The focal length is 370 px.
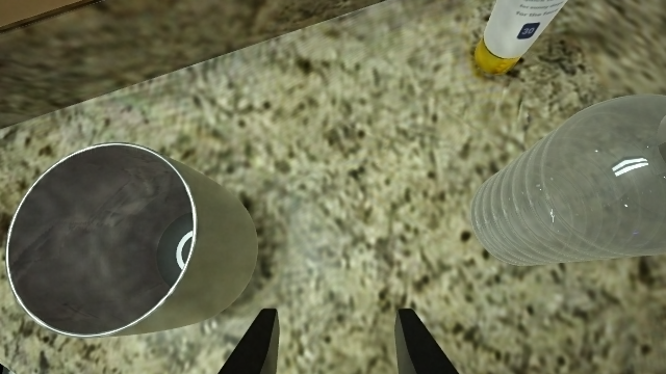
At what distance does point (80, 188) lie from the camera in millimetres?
178

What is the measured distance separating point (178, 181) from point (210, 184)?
50 mm

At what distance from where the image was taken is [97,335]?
138mm

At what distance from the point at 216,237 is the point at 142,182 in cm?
7.5

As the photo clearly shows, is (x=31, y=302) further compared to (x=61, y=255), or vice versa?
(x=61, y=255)

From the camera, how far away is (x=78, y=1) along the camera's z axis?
215mm

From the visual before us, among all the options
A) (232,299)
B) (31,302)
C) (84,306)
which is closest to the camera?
(31,302)

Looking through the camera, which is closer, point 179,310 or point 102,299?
point 179,310

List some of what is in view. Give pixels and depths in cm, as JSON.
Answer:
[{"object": "grey metal cup", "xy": [174, 225], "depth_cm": 24.7}]

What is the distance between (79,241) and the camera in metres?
0.189

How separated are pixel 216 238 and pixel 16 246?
3.16 inches

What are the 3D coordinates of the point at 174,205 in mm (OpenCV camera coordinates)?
(-105, 12, 243)

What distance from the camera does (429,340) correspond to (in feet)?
0.290

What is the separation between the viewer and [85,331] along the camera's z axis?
0.144 metres

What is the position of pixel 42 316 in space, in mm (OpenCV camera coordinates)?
(-114, 51, 144)

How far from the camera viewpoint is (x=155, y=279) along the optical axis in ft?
0.772

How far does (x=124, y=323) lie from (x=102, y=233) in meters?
0.059

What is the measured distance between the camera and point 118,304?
0.645 ft
